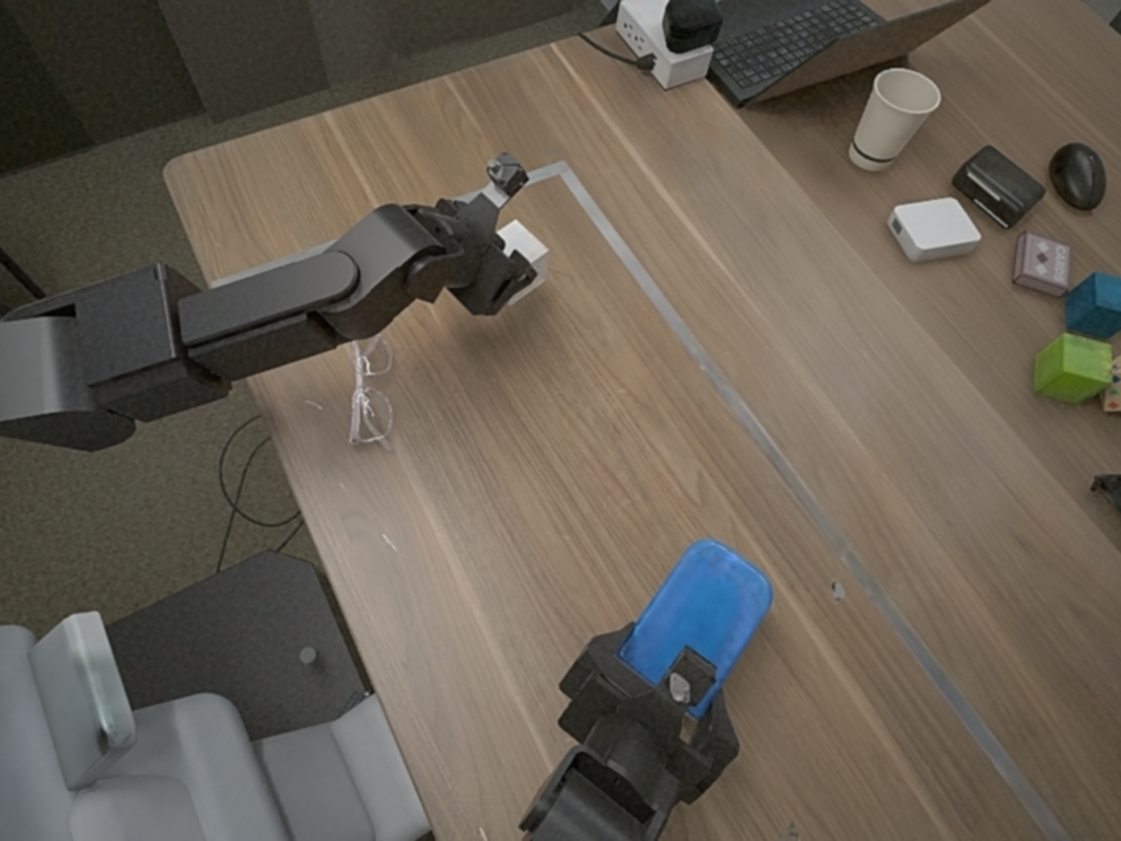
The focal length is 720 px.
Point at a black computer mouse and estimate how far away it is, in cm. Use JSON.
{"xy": [1071, 178], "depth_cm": 100.7}
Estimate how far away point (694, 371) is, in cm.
82.0
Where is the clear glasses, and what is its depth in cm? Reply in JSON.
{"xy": [364, 427], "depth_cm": 73.9}
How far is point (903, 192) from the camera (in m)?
1.012
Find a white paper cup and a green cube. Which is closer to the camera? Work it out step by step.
White paper cup: at (902, 96), depth ≈ 99.0 cm
Green cube: at (1076, 383), depth ≈ 84.5 cm
Compare the depths: 84.5 < 99.0
Closer to the camera: green cube
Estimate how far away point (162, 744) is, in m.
0.747
